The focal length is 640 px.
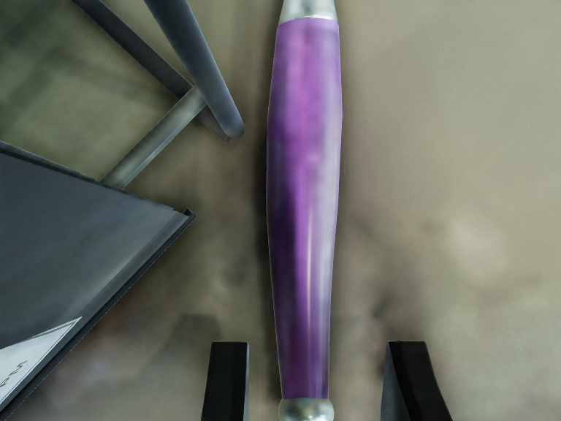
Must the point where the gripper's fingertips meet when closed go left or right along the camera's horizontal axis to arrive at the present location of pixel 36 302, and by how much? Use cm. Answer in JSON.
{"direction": "left", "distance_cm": 4.4}

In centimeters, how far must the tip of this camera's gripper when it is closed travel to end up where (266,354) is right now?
1.9

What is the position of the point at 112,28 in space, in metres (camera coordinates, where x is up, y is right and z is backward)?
(0.041, -0.038, -0.145)

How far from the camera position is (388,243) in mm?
139

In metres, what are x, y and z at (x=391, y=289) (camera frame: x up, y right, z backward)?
(-0.017, 0.024, -0.138)

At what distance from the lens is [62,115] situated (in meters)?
0.148

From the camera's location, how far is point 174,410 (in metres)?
0.139

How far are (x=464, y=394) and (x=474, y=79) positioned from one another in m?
0.068

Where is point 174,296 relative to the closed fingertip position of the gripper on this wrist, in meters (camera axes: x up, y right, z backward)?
(0.013, -0.030, -0.019)

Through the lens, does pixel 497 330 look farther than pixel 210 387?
Yes

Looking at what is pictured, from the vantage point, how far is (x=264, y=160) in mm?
143

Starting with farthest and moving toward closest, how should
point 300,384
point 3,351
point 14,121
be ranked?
1. point 14,121
2. point 300,384
3. point 3,351

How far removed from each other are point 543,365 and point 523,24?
0.074 metres

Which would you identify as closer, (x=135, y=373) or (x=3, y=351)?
(x=3, y=351)

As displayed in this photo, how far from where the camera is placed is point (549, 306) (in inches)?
5.34

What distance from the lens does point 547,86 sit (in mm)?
140

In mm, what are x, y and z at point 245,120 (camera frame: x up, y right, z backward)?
(20, -8, -144)

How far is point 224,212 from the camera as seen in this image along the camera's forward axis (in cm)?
14.3

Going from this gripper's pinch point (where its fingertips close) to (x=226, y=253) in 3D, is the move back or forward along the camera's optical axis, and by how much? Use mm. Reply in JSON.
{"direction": "forward", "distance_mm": 19}

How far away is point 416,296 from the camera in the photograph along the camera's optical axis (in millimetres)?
138

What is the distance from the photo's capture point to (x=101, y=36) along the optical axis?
149mm

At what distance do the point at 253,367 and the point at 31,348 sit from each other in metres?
0.051

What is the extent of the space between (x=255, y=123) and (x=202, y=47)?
0.054m

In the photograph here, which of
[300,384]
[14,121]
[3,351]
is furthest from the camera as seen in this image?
[14,121]

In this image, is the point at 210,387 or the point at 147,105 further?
the point at 147,105

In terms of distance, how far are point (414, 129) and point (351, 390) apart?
0.058m

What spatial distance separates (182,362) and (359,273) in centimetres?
4.3
